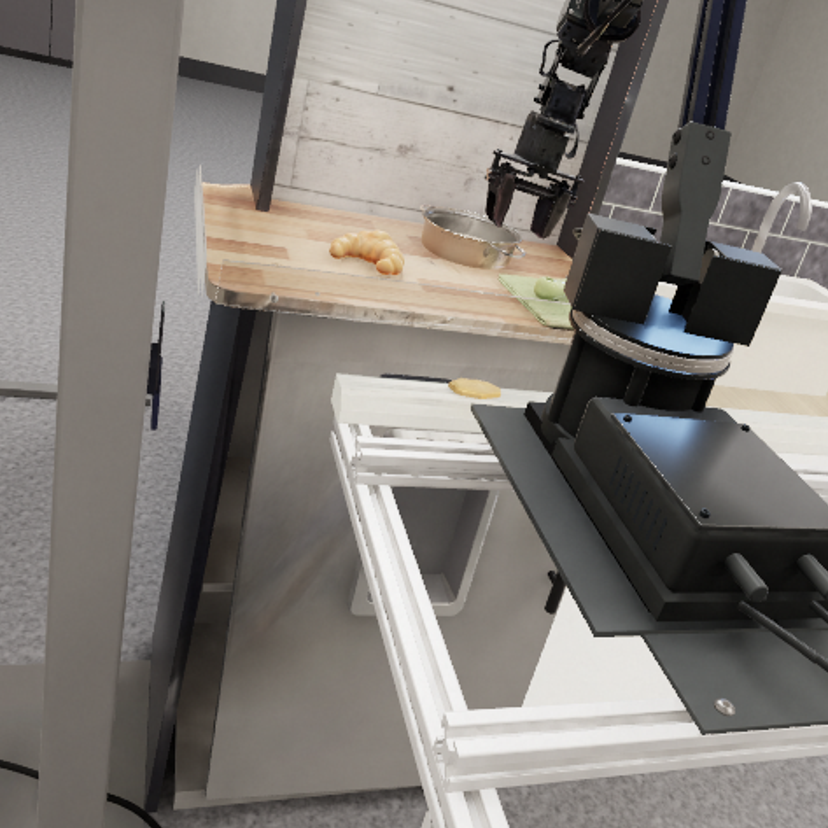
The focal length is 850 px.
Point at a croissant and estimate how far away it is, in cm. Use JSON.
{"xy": [385, 251], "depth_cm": 70.4}
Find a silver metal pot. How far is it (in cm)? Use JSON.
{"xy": [450, 228], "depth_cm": 84.8}
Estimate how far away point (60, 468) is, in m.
0.467
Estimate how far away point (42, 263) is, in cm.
199.0
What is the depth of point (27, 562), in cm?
113.6
